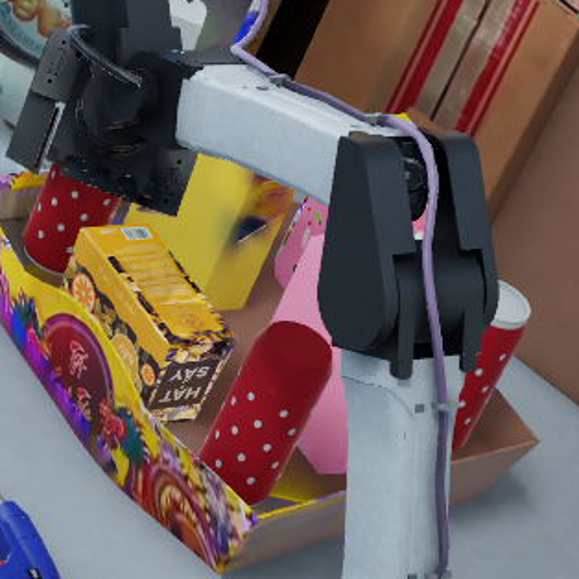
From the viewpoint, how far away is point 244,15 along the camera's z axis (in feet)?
7.785

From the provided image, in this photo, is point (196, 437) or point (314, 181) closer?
point (314, 181)

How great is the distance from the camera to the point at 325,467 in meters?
2.031

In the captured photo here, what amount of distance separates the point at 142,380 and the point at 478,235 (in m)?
0.375

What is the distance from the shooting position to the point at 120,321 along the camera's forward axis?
2004mm

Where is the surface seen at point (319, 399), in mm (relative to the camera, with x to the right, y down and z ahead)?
(22, 78, 2030)

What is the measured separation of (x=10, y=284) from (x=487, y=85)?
0.435 meters

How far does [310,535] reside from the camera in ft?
6.634

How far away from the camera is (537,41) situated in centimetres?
220.8

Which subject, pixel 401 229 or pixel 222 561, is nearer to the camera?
pixel 401 229

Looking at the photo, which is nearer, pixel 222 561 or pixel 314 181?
pixel 314 181

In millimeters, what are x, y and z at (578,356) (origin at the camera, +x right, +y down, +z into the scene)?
(232, 54, 2296)

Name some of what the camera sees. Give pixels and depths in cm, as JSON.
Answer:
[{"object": "red polka-dot cylinder", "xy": [260, 428], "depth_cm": 193.2}, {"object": "blue glue gun", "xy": [28, 574], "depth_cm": 186.5}]

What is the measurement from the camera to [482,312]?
170.0 centimetres

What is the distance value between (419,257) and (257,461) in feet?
1.044

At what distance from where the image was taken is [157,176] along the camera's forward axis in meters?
2.025

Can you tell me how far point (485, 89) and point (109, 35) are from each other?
17.77 inches

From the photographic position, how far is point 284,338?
192.4 centimetres
